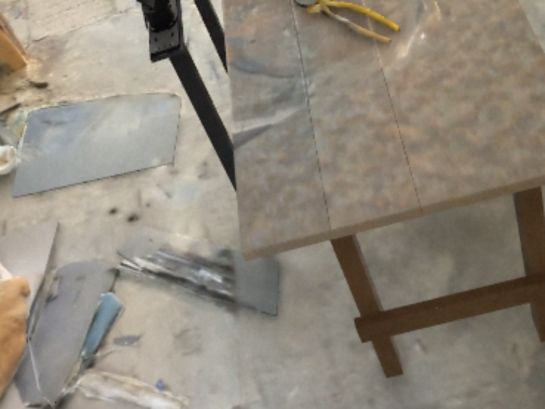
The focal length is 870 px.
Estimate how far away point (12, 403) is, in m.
2.40
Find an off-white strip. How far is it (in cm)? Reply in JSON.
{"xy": [133, 394], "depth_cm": 234.2}
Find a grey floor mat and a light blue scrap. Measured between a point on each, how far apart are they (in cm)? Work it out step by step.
Grey floor mat: pixel (55, 143), depth ≈ 314.2 cm
Light blue scrap: pixel (99, 331), depth ≈ 249.9 cm
Gap in the image plane ≈ 58.0 cm
Depth gap = 314.2 - 249.9 = 64.3 cm
Total distance = √(gap in the image plane² + depth gap²) = √(58.0² + 64.3²) = 86.6 cm
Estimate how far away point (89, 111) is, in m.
3.22
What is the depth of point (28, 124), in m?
3.26
